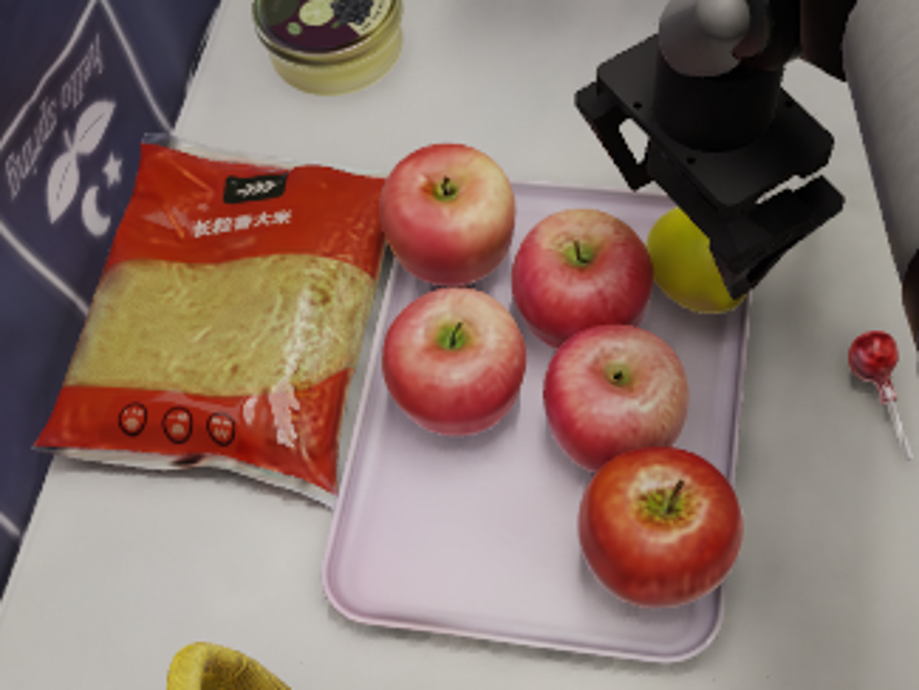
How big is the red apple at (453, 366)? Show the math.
Actual span: about 8.1 cm
Edges: (453, 288), (453, 434)
Apparent span = 434 - 288 = 146 px
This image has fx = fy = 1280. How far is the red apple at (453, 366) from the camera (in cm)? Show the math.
Distance = focal length * actual span / apparent span = 1280 * 8.1 / 146 = 71.0 cm
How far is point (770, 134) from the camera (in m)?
0.58
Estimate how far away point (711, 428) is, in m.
0.73
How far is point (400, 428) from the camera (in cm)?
74.4
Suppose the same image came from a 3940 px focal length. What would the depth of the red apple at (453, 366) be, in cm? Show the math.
Distance = focal length * actual span / apparent span = 3940 * 8.1 / 146 = 218.6 cm
